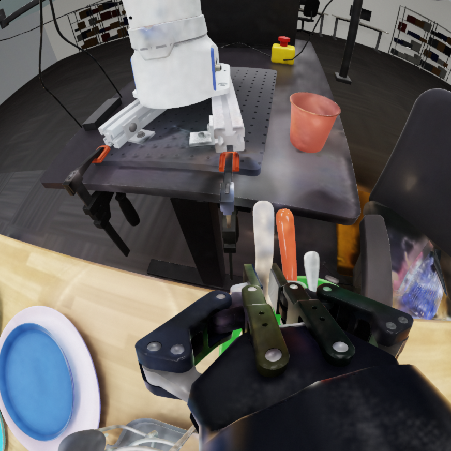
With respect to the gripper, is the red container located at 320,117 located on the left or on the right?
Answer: right
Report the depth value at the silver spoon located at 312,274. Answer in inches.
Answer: 8.7 inches
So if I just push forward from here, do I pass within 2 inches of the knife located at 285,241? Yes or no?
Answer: yes
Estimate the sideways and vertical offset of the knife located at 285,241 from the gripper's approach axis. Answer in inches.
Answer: 1.3 inches right, then 0.5 inches up
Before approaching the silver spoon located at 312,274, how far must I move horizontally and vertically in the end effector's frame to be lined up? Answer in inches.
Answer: 2.5 inches right, then 0.8 inches down
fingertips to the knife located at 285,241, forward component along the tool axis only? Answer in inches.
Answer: 1.8 inches
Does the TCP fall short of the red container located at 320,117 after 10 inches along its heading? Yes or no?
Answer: no
